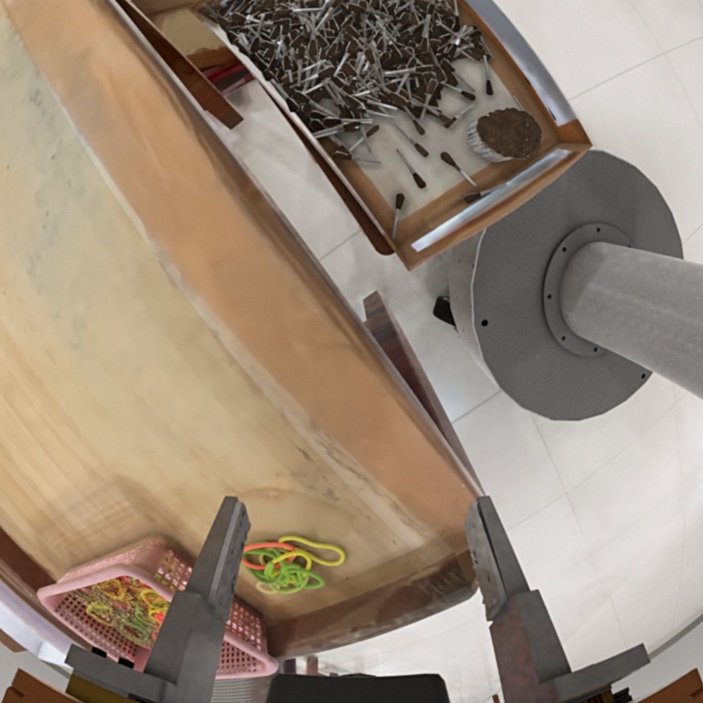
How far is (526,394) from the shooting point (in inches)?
24.59

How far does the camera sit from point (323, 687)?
0.106 feet

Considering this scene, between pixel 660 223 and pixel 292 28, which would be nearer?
pixel 292 28

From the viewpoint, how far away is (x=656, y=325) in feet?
1.08

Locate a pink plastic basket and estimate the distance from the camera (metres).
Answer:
(146, 565), 0.187 metres

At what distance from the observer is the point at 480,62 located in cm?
26.4

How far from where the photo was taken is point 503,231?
20.87 inches

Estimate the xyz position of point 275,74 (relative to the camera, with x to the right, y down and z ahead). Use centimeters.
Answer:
(-6.9, -24.7, 25.2)

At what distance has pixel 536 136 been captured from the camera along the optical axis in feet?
0.82

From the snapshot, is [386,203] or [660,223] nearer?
[386,203]

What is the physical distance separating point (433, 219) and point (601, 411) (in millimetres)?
616

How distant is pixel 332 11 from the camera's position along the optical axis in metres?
0.23

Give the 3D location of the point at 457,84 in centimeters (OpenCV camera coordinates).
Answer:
(10.1, -25.5, 27.0)

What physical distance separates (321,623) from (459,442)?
0.650 feet

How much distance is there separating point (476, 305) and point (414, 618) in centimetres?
48.2

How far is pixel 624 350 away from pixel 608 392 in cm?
27.2

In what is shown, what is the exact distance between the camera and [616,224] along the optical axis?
20.38 inches

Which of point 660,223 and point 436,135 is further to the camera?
point 660,223
